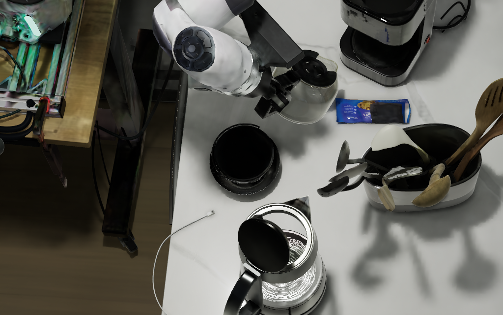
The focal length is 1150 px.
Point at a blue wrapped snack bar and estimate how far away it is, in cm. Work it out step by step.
Position in the image: (366, 111)
Edge pixels: (336, 110), (410, 111)
Apparent size = sqrt((410 - 336)^2 + (111 - 110)^2) = 74 px
Actual size ≈ 14.0 cm
Distance from the camera = focal length * actual size / apparent size = 1150 * 14.0 / 74 = 217.6 cm
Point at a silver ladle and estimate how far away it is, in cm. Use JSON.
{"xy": [341, 159], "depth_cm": 189.4}
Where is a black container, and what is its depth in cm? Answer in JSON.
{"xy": [238, 164], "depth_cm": 216.5}
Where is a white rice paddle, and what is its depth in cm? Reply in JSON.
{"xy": [387, 138], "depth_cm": 195.6}
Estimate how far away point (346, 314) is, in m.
2.046
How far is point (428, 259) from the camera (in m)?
2.076
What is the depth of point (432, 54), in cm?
223.5
